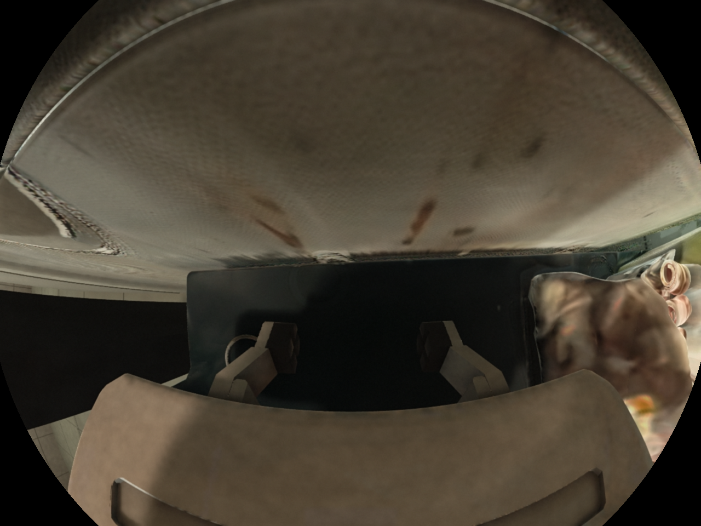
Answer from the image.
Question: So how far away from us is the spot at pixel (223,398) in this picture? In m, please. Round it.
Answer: The depth of the spot at pixel (223,398) is 0.07 m.

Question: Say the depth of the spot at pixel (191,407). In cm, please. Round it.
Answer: From the viewpoint of this photo, the spot at pixel (191,407) is 6 cm away.

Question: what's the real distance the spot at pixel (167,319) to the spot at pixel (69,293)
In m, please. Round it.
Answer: From the spot at pixel (167,319) to the spot at pixel (69,293) it is 1.47 m.

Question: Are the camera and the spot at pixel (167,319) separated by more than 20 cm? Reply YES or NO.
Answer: YES

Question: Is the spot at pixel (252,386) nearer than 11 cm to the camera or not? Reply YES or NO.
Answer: YES

